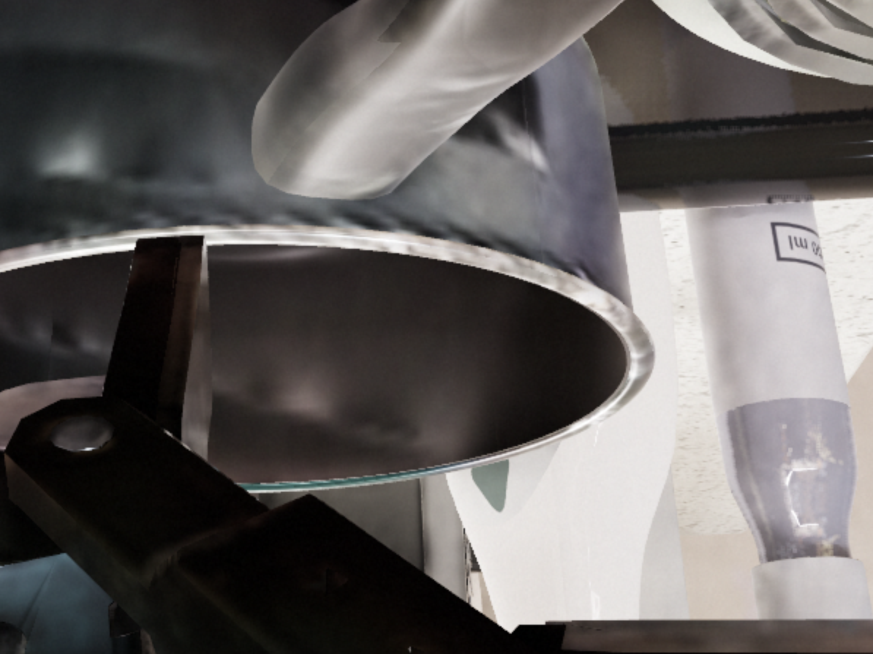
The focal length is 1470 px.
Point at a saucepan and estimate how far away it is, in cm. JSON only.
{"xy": [70, 120], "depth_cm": 29.2}
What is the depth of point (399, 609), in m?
0.088
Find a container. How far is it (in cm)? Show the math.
Pixel: (775, 444)
Endpoints: (715, 423), (849, 403)
Size in pixels = √((849 - 715)² + (423 - 403)²) = 135 px
Real size ≈ 4.6 cm
Depth = focal length · real size / size in pixels = 1470 · 4.6 / 135 = 50.1 cm
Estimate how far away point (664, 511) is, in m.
0.689
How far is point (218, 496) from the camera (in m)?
0.105
